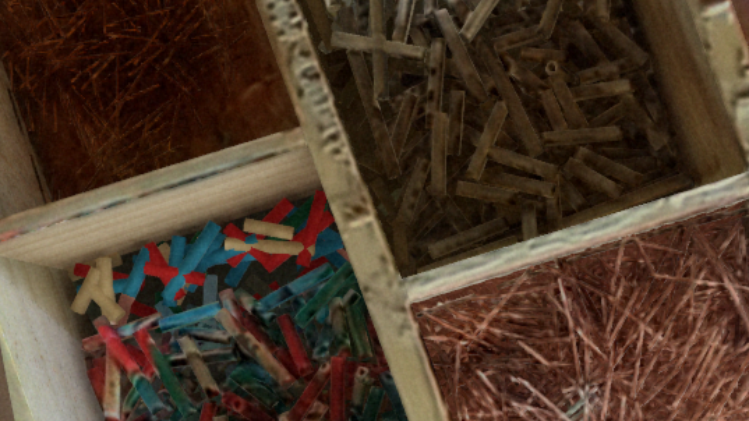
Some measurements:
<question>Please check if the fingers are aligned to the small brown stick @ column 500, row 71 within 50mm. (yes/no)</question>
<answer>yes</answer>
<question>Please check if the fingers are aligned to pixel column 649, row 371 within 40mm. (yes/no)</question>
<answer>no</answer>
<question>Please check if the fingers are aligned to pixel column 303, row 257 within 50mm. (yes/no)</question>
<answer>yes</answer>
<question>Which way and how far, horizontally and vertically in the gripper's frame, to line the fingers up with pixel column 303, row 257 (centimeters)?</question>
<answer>2.0cm to the left and 3.3cm down</answer>
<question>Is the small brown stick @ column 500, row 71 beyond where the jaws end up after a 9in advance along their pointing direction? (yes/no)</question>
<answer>no</answer>
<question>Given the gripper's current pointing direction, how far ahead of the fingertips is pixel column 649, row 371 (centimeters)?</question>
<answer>~7.3cm</answer>
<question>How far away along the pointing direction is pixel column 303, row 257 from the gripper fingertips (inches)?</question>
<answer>~4.5in</answer>
